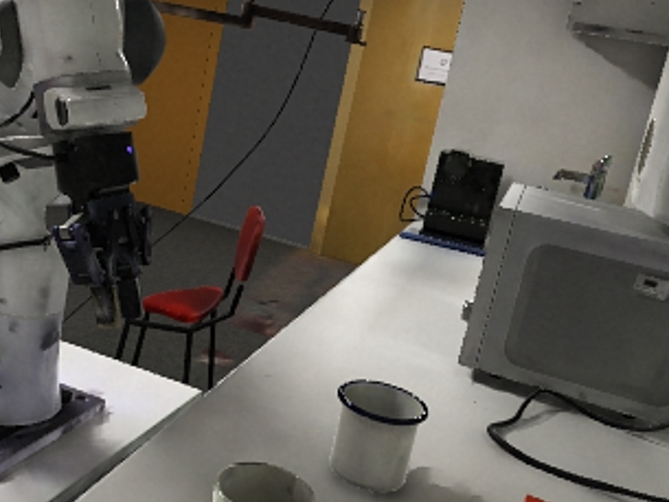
The camera sees the grey microwave at (602, 323) at a depth of 43.0 inches.
The real-world distance between the white cup at (369, 452) and the grey microwave at (602, 323) is approximately 18.4 inches.
Measured from the camera, the white cup at (369, 452) is 30.3 inches away.
